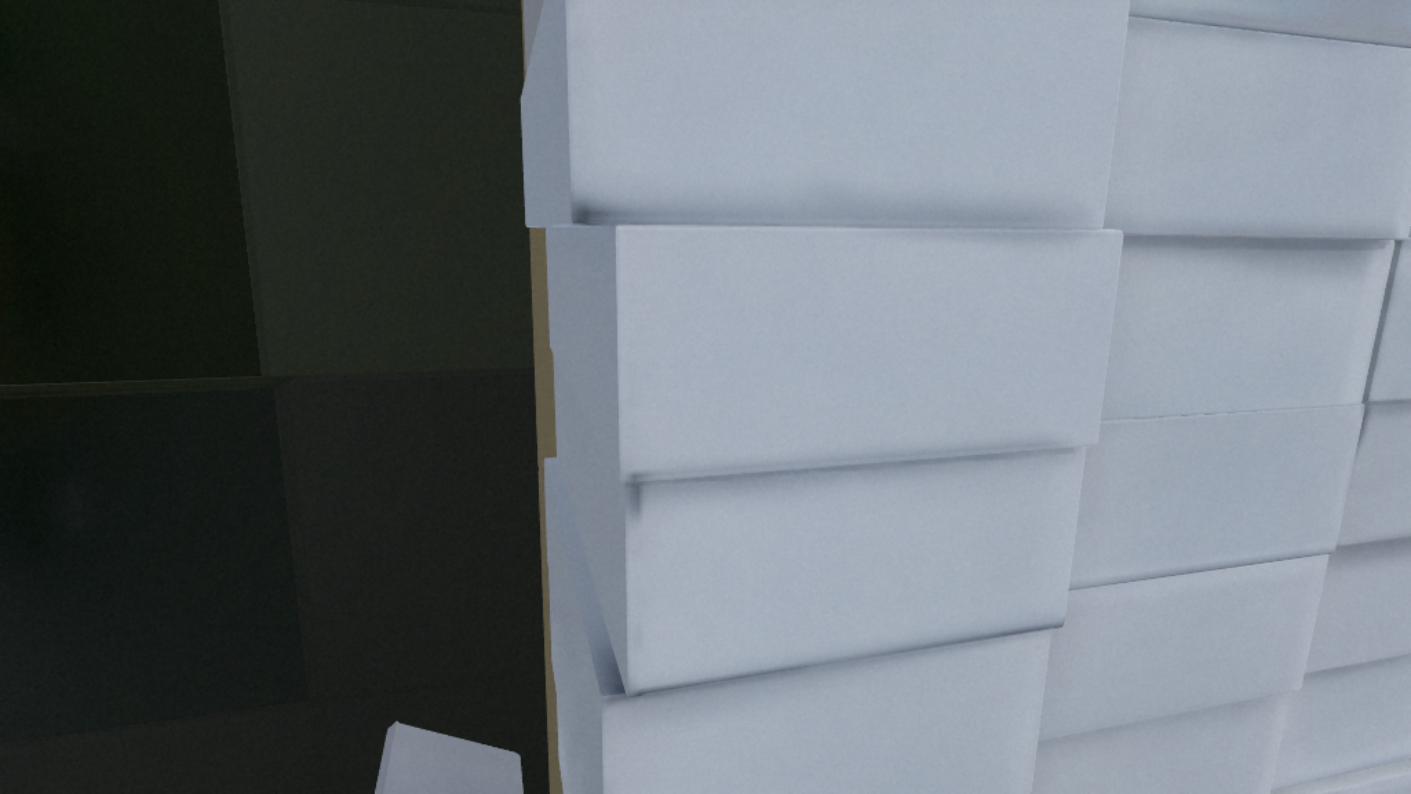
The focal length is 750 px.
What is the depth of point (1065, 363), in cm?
14.0
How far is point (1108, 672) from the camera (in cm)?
18.7
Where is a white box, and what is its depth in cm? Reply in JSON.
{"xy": [726, 360], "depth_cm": 12.2}
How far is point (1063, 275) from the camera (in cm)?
13.6
